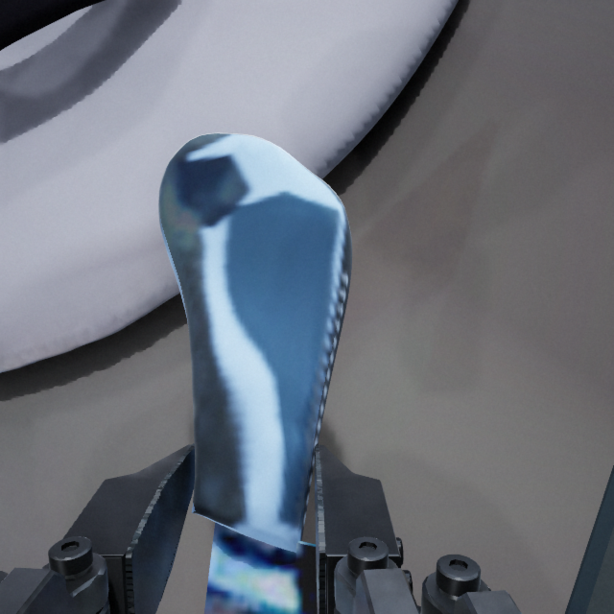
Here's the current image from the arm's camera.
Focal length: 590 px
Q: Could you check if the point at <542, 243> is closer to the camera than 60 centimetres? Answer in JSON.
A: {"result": true}
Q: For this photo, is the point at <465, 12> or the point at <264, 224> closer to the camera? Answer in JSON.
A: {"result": "point at <264, 224>"}
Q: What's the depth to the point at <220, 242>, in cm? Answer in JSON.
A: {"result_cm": 15.8}
